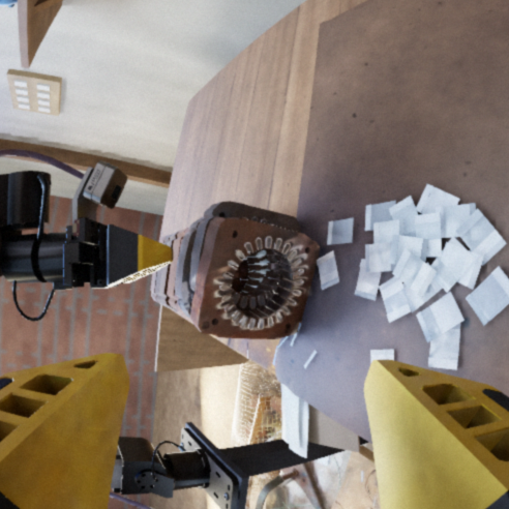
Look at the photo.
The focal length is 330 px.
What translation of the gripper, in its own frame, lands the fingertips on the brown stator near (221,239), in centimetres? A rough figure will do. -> left 3 centimetres, down 4 centimetres, forward 20 centimetres
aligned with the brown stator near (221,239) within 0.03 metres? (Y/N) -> N
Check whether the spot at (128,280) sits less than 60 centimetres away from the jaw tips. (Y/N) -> Y
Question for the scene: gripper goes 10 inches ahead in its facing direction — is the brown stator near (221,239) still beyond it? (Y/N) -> N
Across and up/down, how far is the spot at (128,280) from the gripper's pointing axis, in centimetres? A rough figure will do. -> left 13 centimetres, down 10 centimetres
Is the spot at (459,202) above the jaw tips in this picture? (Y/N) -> Y
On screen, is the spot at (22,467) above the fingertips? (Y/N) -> N
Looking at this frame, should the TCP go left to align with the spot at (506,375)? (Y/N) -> N
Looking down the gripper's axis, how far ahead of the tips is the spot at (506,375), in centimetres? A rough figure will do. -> roughly 5 centimetres
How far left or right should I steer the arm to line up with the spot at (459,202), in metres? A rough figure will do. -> right 0.17 metres
